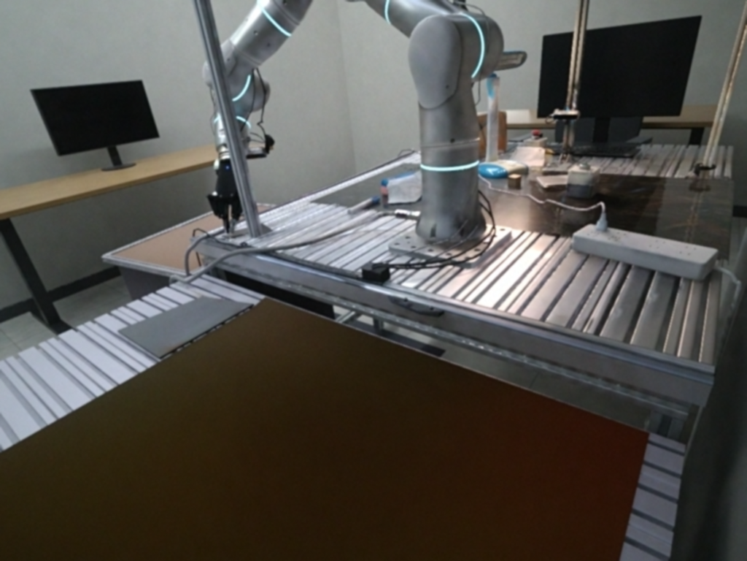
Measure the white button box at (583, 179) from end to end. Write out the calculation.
Real span ≈ 9.4 cm
Edges: (581, 197), (585, 163)
Span in the image = √((585 − 581)² + (197 − 163)²) = 34 px
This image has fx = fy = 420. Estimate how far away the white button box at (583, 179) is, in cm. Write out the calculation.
Depth = focal length × real span / span in the image = 420 × 9.4 / 34 = 116.1 cm
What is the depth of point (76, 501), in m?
0.573
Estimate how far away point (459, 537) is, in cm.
48.1
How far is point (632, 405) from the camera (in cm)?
146.9
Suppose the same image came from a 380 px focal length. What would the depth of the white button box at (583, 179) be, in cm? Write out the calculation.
Depth = focal length × real span / span in the image = 380 × 9.4 / 34 = 105.1 cm
